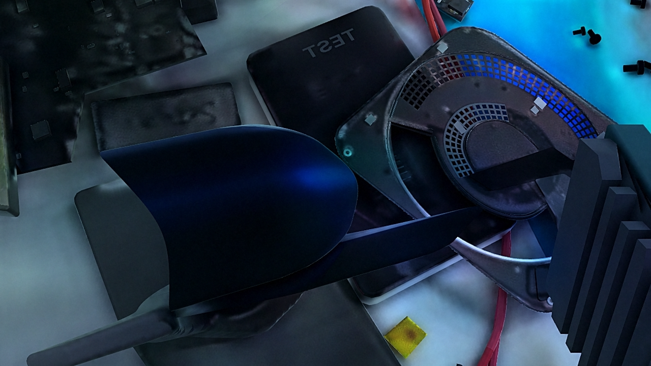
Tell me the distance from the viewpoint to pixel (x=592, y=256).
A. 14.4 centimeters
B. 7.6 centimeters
B.
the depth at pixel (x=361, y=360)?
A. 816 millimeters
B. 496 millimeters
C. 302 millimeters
C.
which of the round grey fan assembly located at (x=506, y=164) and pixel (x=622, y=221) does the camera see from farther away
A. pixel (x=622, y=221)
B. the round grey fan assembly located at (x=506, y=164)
B.
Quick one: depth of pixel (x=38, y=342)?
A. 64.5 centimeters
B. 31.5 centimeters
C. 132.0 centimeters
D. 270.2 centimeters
B.
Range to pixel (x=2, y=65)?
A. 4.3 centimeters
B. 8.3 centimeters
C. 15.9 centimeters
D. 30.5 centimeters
D.
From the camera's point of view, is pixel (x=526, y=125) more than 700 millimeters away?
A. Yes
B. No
B.
